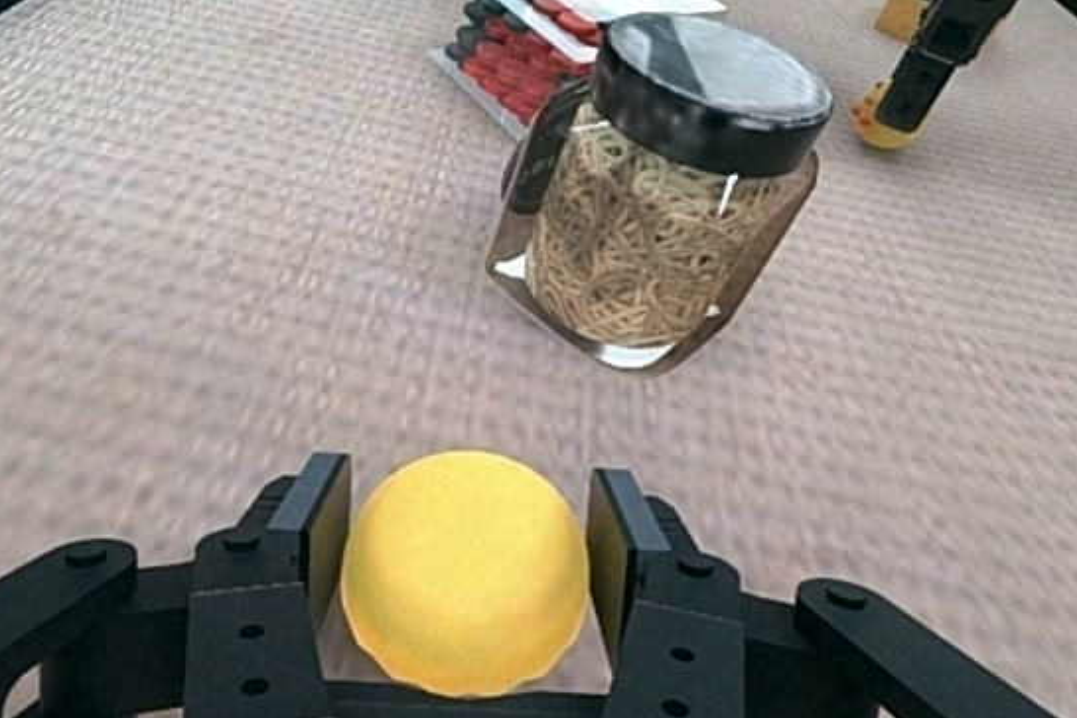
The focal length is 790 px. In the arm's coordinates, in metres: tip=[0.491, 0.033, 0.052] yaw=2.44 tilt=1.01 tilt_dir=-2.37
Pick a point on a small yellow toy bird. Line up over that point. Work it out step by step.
Small yellow toy bird: at (870, 129)
Spot straight below the gripper: (431, 630)
Error right in the image ≈ 0.207 m
Error up in the image ≈ 0.289 m
Image right, in the arm's axes = (cos(yaw), sin(yaw)) = (cos(2.44), sin(2.44)) = (-0.764, 0.645)
Image up, in the arm's axes = (-sin(yaw), cos(yaw)) = (-0.645, -0.764)
Move = error right * image right + error up * image up = 0.207 * (-0.764, 0.645) + 0.289 * (-0.645, -0.764) = (-0.345, -0.087) m
Goal = tip + move = (0.491, 0.033) + (-0.345, -0.087) = (0.146, -0.054) m
Length of the move = sqrt((-0.345)^2 + (-0.087)^2) = 0.356 m
Lined up before moving (within 0.02 m)? 0.356 >= 0.02, so no
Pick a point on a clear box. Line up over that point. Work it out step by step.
Clear box: at (513, 75)
Spot straight below the gripper: (431, 630)
Error right in the image ≈ 0.013 m
Error up in the image ≈ 0.235 m
Image right, in the arm's axes = (cos(yaw), sin(yaw)) = (cos(2.44), sin(2.44)) = (-0.764, 0.645)
Image up, in the arm's axes = (-sin(yaw), cos(yaw)) = (-0.645, -0.764)
Move = error right * image right + error up * image up = 0.013 * (-0.764, 0.645) + 0.235 * (-0.645, -0.764) = (-0.162, -0.171) m
Goal = tip + move = (0.491, 0.033) + (-0.162, -0.171) = (0.329, -0.138) m
Length of the move = sqrt((-0.162)^2 + (-0.171)^2) = 0.236 m
Lined up before moving (within 0.02 m)? 0.236 >= 0.02, so no
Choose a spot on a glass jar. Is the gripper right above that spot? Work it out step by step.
Glass jar: at (586, 269)
Spot straight below the gripper: (431, 630)
Error right in the image ≈ 0.034 m
Error up in the image ≈ 0.098 m
Image right, in the arm's axes = (cos(yaw), sin(yaw)) = (cos(2.44), sin(2.44)) = (-0.764, 0.645)
Image up, in the arm's axes = (-sin(yaw), cos(yaw)) = (-0.645, -0.764)
Move = error right * image right + error up * image up = 0.034 * (-0.764, 0.645) + 0.098 * (-0.645, -0.764) = (-0.089, -0.053) m
Goal = tip + move = (0.491, 0.033) + (-0.089, -0.053) = (0.402, -0.020) m
Length of the move = sqrt((-0.089)^2 + (-0.053)^2) = 0.104 m
Lined up (within 0.02 m)? 0.104 >= 0.02, so no
